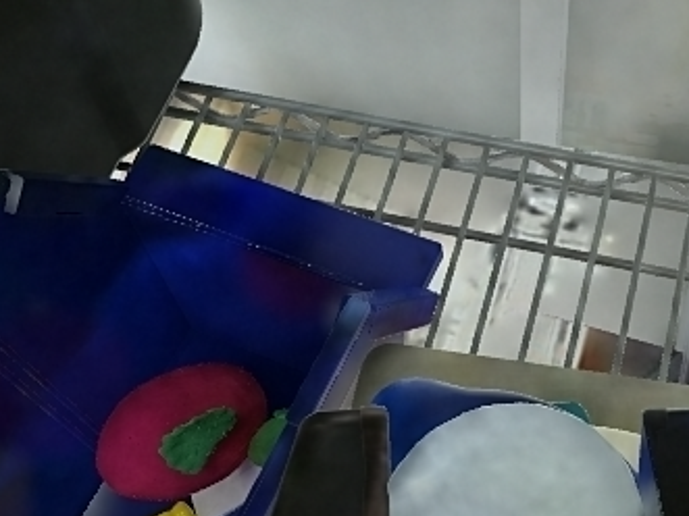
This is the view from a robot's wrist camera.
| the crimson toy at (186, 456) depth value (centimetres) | 36 |
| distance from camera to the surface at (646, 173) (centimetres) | 46 |
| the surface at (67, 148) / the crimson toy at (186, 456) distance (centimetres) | 16 |
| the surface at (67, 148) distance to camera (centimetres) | 45 |
